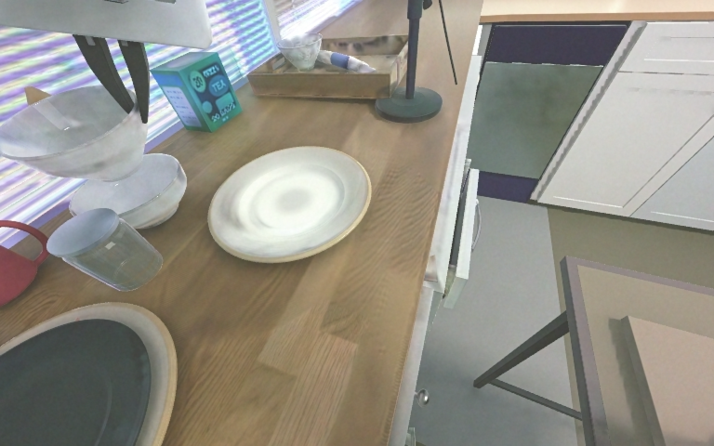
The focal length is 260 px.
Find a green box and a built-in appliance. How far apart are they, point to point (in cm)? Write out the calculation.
Green box: pixel (201, 95), depth ≈ 57.0 cm
Built-in appliance: pixel (521, 84), depth ≈ 120.7 cm
Difference across the image ≈ 115.2 cm
Depth difference = 120.7 - 57.0 = 63.7 cm
Total distance = √(difference across the image² + depth difference²) = √(115.2² + 63.7²) = 131.6 cm
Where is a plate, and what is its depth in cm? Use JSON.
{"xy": [125, 315], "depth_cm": 30.6}
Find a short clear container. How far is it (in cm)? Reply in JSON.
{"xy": [132, 264], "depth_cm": 33.1}
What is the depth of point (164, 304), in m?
0.34
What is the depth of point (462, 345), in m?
1.18
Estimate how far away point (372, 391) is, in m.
0.26
